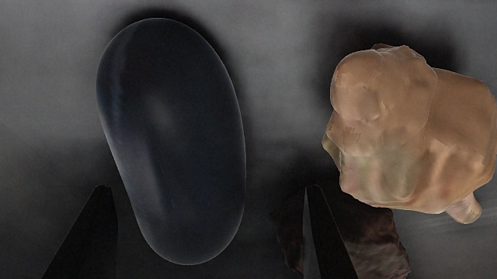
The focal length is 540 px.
The distance separating point (383,219) from the fingertips is 0.04 m.
Along the tool axis, point (320,183) sits beyond the tool tip by 0.02 m.
The left/right gap between the gripper fingers and point (320,183) measures 0.03 m right.
The range from the camera to point (285,232) is 0.13 m.
